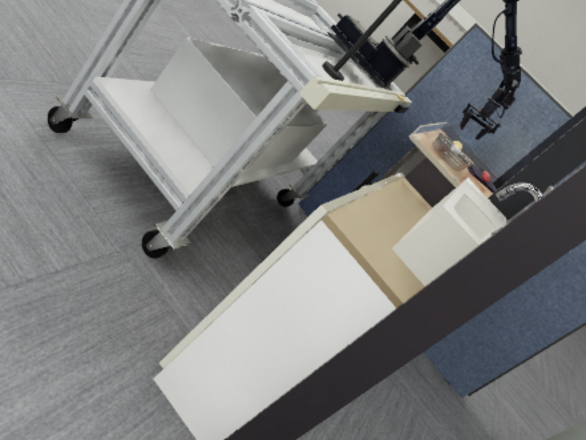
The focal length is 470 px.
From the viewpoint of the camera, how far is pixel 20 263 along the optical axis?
815 millimetres

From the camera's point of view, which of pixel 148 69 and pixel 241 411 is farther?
pixel 148 69

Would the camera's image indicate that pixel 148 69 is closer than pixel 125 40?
No

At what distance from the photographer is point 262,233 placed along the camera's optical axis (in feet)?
4.533

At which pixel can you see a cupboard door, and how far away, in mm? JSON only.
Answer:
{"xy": [267, 262], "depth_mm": 696}

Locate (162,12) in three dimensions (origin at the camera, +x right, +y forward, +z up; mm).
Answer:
(-559, 1992, 891)

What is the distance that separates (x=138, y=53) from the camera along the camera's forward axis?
5.236 ft

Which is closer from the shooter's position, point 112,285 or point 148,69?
point 112,285

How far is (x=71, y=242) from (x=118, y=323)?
0.184 m

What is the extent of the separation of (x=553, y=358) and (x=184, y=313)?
7.325ft

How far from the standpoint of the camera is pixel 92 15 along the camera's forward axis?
155.3 cm

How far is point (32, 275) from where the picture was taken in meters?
0.815

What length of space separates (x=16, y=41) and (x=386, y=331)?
1164 millimetres

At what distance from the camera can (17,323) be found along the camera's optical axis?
2.457 ft

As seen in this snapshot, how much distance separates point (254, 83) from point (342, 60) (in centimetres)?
21.5

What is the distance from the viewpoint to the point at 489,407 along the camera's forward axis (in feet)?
5.334

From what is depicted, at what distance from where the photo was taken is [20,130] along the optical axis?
1007 millimetres

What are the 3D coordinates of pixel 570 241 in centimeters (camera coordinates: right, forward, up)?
(30.0, 50.7, -2.2)
